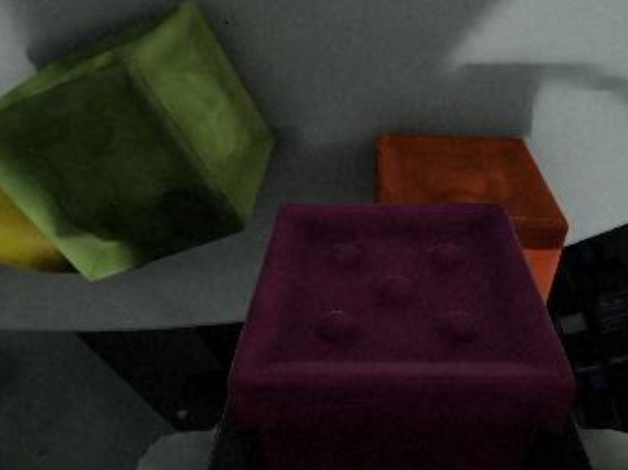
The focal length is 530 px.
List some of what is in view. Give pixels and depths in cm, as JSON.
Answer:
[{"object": "light green cube", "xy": [163, 141], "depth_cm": 13.7}, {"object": "pink cube", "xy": [439, 335], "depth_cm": 9.3}]

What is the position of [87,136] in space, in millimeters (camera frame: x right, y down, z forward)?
(-57, -26, 141)

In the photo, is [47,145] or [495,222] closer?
[495,222]

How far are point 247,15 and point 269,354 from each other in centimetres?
11.8

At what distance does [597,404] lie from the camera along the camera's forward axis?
0.905 ft

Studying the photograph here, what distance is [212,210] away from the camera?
0.150 metres

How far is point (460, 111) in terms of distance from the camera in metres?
0.179

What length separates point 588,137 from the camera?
0.180 m

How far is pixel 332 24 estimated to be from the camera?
0.165 metres

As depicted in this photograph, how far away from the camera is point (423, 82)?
0.173 m

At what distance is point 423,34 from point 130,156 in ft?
0.314

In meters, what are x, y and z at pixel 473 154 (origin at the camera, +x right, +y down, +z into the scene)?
(0.056, -0.028, 0.179)

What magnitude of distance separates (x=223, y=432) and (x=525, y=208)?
0.108 metres

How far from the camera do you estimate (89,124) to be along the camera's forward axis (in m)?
0.139

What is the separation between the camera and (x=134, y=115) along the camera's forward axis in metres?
0.135

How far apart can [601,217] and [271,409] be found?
167 mm

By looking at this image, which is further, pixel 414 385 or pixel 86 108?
pixel 86 108

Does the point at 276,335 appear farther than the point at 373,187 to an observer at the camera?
No
